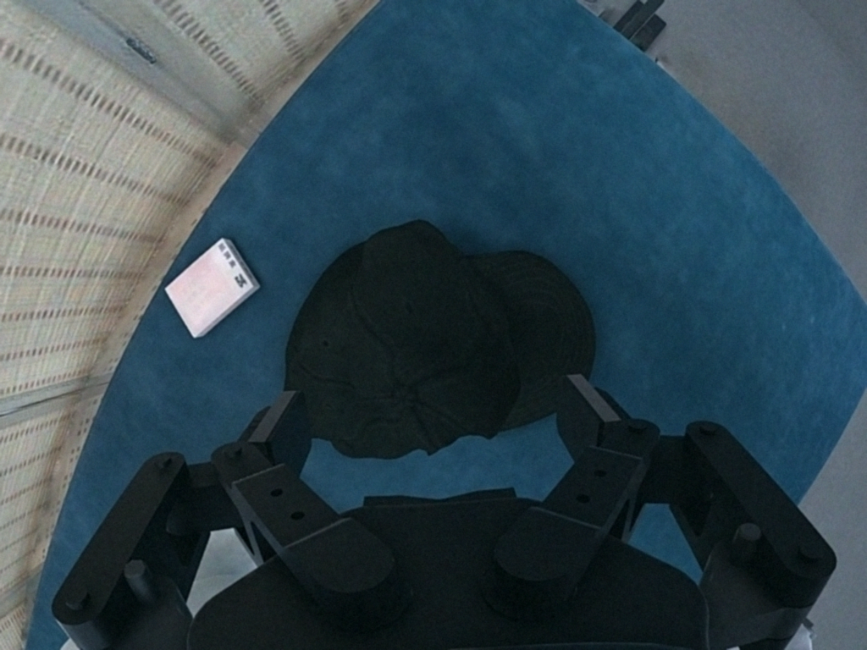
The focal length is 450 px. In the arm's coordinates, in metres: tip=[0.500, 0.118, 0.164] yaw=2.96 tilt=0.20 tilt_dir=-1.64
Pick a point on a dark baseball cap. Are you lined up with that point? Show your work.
Dark baseball cap: pixel (408, 329)
Spot straight below the gripper: (433, 357)
Error right in the picture ≈ -0.012 m
Error up in the picture ≈ 0.019 m
Picture right, in the arm's axes = (cos(yaw), sin(yaw)) = (cos(2.96), sin(2.96)) = (-0.984, 0.181)
Picture up, in the arm's axes = (-sin(yaw), cos(yaw)) = (-0.181, -0.984)
Move = error right × picture right + error up × picture up = -0.012 × (-0.984, 0.181) + 0.019 × (-0.181, -0.984) = (0.008, -0.021) m
New position = tip + move = (0.500, 0.118) + (0.008, -0.021) = (0.508, 0.097) m
Length of the move = √(0.008² + (-0.021)²) = 0.022 m
Lined up (within 0.02 m)? 0.022 ≥ 0.02, so no
